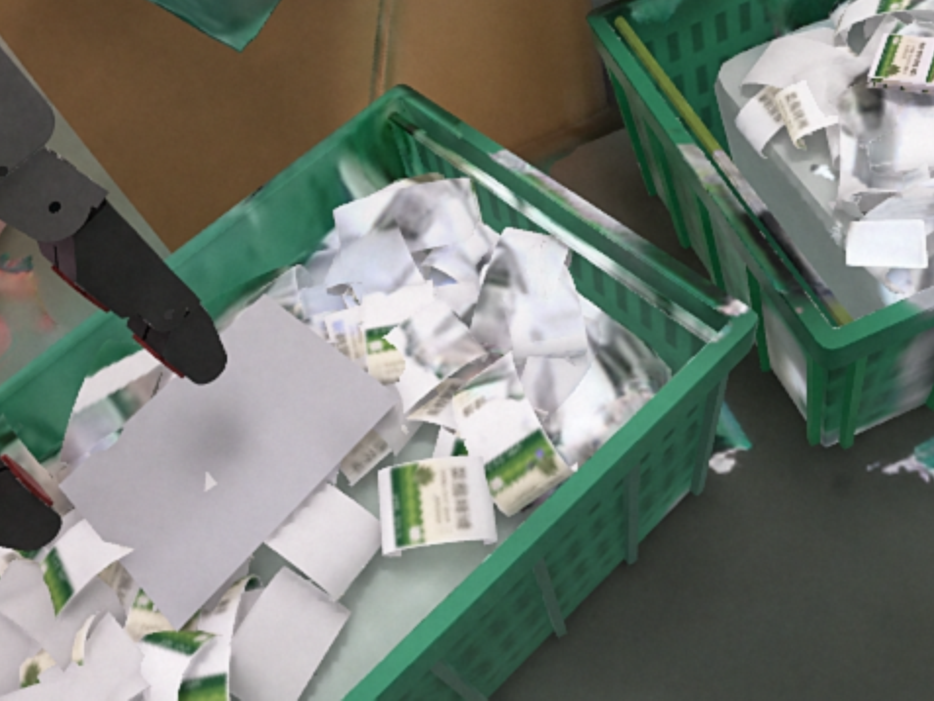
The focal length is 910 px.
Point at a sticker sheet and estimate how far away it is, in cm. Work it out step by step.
Pixel: (273, 408)
Edge pixels: (128, 548), (326, 341)
Size in the image = √((326 − 128)² + (548 − 341)²) = 286 px
Physical size ≈ 18.3 cm
Distance from the camera = focal length × physical size ÷ size in the image = 910 × 18.3 ÷ 286 = 58.2 cm
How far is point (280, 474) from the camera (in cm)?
58.8
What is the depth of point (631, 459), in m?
0.552
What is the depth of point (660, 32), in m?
0.832
